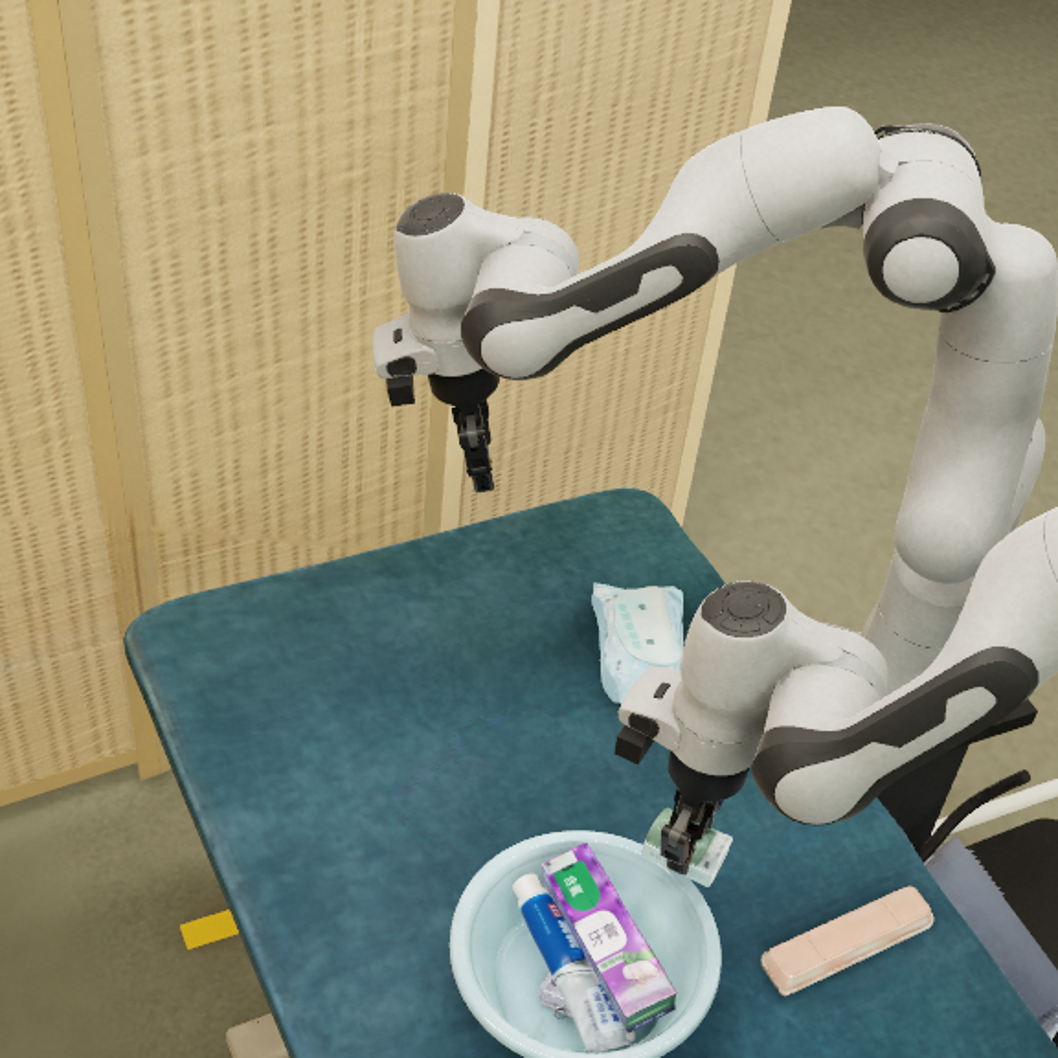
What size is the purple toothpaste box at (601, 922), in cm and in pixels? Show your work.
Physical span ≈ 18.6 cm
Edges: (563, 852), (655, 1019)
Span in the image = sqrt((655 - 563)^2 + (1019 - 852)^2) = 191 px
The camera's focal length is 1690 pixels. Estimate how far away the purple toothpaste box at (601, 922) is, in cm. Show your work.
Depth = focal length * physical span / span in the image = 1690 * 18.6 / 191 = 164.6 cm
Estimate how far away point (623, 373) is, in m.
2.73
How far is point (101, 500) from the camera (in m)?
2.26
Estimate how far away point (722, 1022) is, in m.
1.68
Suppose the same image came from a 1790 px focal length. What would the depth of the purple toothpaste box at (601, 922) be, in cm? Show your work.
Depth = focal length * physical span / span in the image = 1790 * 18.6 / 191 = 174.3 cm
